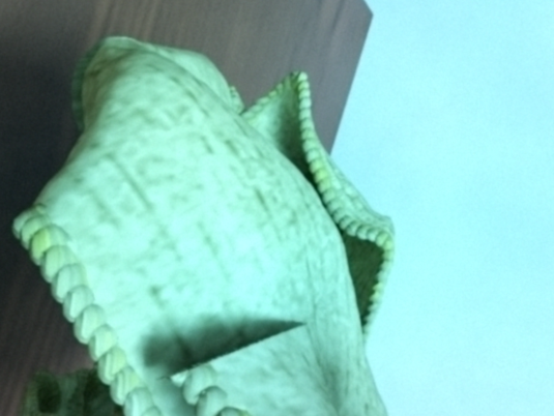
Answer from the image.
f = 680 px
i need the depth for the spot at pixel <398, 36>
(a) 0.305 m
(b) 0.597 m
(b) 0.597 m
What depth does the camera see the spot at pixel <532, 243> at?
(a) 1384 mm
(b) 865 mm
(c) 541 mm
(c) 541 mm
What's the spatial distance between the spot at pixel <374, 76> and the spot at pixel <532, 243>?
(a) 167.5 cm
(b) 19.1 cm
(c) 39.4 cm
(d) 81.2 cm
(b) 19.1 cm
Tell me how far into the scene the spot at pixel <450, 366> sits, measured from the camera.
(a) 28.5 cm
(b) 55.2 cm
(b) 55.2 cm
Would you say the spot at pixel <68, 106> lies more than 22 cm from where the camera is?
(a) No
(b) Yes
(b) Yes
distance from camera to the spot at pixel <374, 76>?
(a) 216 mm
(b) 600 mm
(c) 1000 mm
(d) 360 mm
(b) 600 mm
